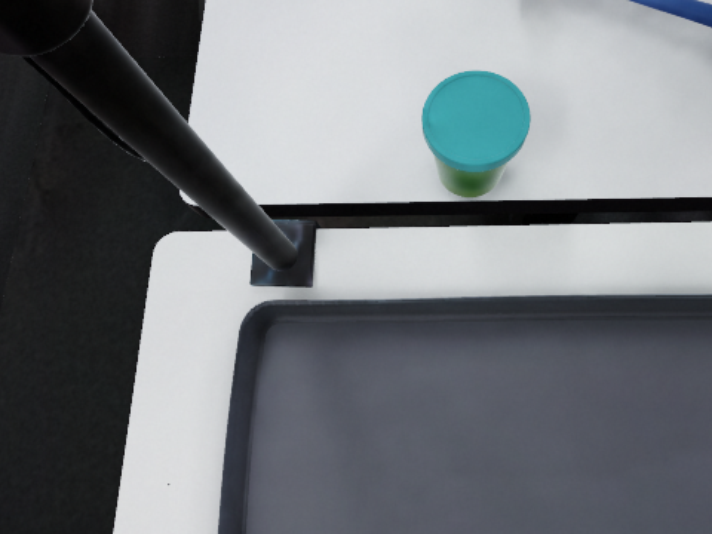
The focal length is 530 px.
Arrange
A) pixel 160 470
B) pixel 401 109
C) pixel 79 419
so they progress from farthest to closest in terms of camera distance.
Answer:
1. pixel 79 419
2. pixel 401 109
3. pixel 160 470

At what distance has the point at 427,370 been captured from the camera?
1.215 feet

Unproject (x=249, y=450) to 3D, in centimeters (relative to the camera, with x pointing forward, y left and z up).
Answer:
(37.5, 7.3, -12.8)

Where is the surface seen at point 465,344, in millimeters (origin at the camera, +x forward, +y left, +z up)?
(371, -78, -56)

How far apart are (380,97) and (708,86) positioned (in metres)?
0.269

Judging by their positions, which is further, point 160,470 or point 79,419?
point 79,419

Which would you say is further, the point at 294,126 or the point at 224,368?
the point at 294,126

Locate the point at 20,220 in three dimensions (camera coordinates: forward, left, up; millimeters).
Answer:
(1365, 823, 115)

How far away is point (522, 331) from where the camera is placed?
36.7cm

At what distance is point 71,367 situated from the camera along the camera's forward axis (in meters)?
1.237

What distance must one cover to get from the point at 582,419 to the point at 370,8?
389 mm

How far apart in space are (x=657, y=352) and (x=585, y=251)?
86mm

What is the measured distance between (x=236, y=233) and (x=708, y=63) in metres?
0.402

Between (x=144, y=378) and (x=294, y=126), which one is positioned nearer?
(x=144, y=378)

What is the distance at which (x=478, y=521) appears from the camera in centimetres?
33.9

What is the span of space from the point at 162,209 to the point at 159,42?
1.616ft

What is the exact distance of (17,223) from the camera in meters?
1.369

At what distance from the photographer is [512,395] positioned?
1.169ft

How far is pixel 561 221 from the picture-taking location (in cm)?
79.8

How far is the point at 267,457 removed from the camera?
37.2 cm

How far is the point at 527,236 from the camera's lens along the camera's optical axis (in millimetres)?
388

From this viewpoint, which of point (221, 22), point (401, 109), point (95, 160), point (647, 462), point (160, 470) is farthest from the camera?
point (95, 160)

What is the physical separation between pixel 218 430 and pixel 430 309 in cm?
17.5
